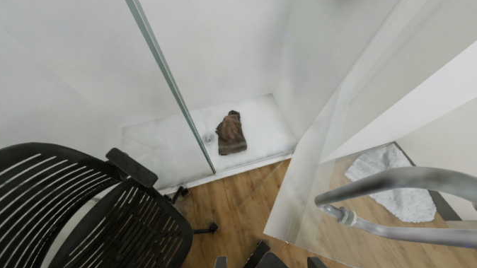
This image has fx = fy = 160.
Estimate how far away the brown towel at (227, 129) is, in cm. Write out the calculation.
Physical size ~ 34.3 cm
Endpoints: (225, 116), (233, 153)
Size in the image = sqrt((233 - 225)**2 + (153 - 116)**2) = 38 px
Distance from the camera = focal length * physical size / size in the image = 160 * 34.3 / 38 = 144.4 cm
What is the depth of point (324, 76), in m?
0.920
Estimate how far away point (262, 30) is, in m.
1.100
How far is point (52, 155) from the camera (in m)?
0.465
